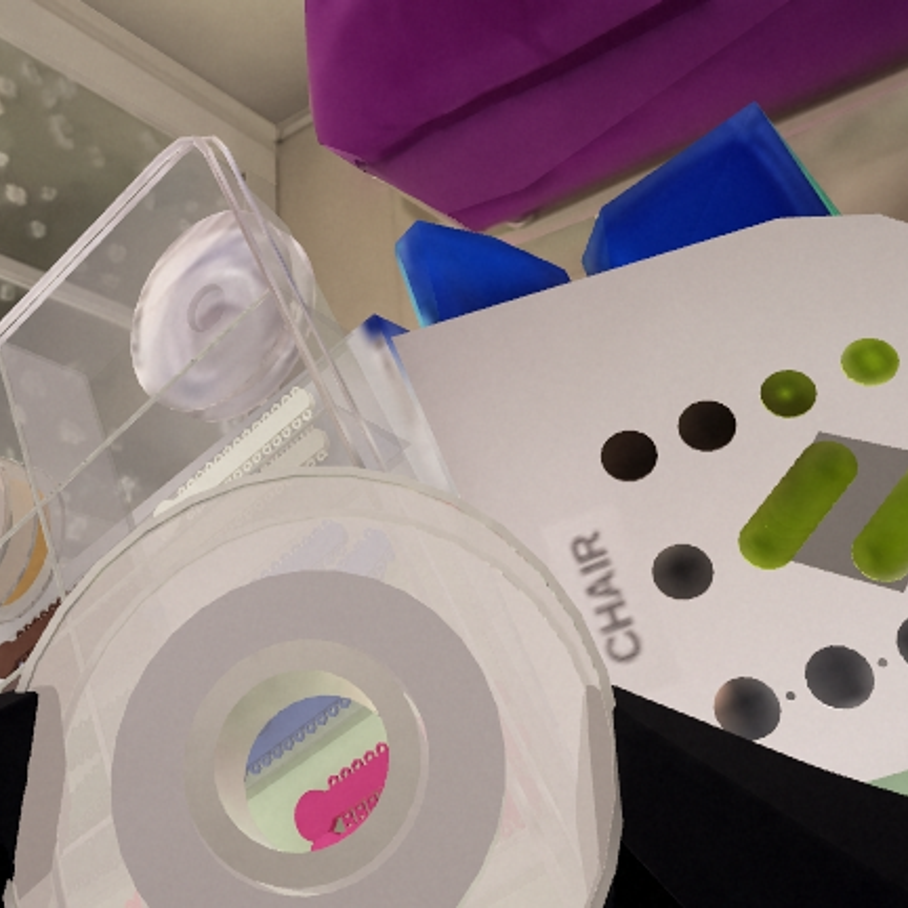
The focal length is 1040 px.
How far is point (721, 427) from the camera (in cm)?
23.1
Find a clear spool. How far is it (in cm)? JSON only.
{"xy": [463, 686], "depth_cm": 8.2}
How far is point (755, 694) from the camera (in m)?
0.20
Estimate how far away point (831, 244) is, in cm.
24.4
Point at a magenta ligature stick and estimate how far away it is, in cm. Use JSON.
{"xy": [320, 812], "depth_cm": 23.0}
